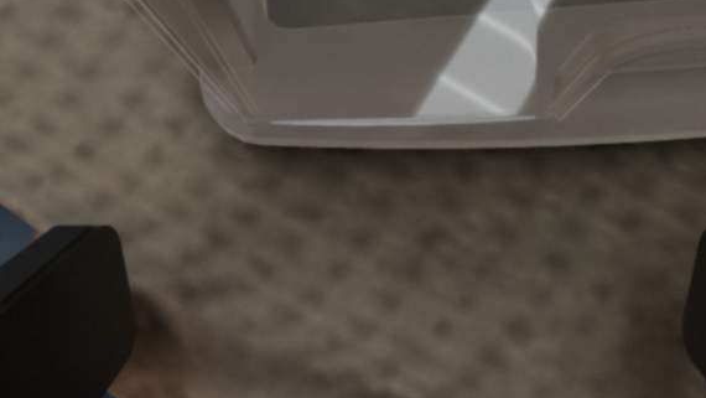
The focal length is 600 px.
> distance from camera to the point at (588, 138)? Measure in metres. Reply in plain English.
From the viewpoint of this photo, the point at (588, 138) is 0.120 m away.
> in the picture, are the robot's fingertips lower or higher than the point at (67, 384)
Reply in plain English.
The robot's fingertips are higher in the picture.
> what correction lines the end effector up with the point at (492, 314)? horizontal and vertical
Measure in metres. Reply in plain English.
Lining the jaws up with the point at (492, 314) requires a translation of 0.017 m right and 0.021 m down.
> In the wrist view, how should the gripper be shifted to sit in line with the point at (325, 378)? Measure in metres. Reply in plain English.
The lateral and vertical move bringing the gripper in line with the point at (325, 378) is 0.016 m left and 0.032 m down.
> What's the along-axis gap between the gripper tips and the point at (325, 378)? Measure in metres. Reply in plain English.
The remaining forward travel before the fingers are even with the point at (325, 378) is 0.012 m.
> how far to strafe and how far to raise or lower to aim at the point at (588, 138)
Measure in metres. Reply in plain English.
Pointing the fingers straight at the point at (588, 138) calls for a shift of 0.037 m right and 0.012 m up.
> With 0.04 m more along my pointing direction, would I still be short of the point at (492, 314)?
Nope.
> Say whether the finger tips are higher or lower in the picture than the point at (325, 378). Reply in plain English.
The finger tips are higher in the picture.
